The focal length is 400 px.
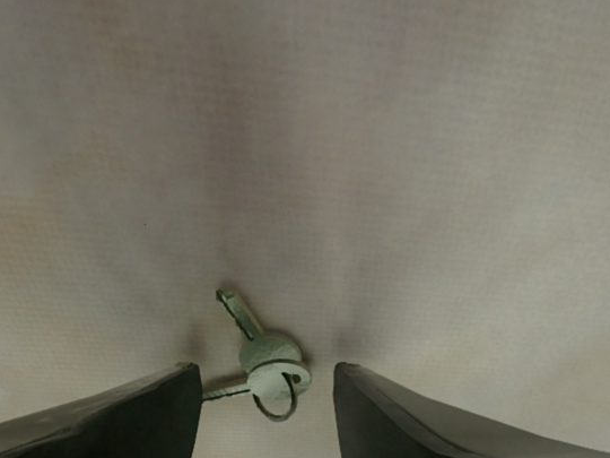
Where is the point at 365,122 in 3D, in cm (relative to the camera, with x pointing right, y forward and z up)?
(1.1, 7.5, 2.0)

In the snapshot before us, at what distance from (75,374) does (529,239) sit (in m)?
0.12

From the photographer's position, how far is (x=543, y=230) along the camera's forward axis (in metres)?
0.09

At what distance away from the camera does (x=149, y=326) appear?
0.329 ft

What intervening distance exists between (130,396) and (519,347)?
0.10m

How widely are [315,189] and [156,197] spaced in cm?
3.2

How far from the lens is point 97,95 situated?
0.07 meters

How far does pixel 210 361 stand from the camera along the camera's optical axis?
10.8cm

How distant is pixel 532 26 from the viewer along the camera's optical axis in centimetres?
6.7

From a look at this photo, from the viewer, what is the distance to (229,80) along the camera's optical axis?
69 millimetres

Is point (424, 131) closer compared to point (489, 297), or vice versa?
point (424, 131)

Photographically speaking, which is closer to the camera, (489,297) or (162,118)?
(162,118)

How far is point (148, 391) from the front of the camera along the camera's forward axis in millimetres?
67

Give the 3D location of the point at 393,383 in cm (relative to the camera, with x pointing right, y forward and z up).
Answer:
(1.6, 7.5, -2.8)

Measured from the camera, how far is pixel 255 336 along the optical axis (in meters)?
0.10

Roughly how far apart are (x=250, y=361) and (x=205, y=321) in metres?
0.02

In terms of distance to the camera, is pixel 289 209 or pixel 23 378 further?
pixel 23 378
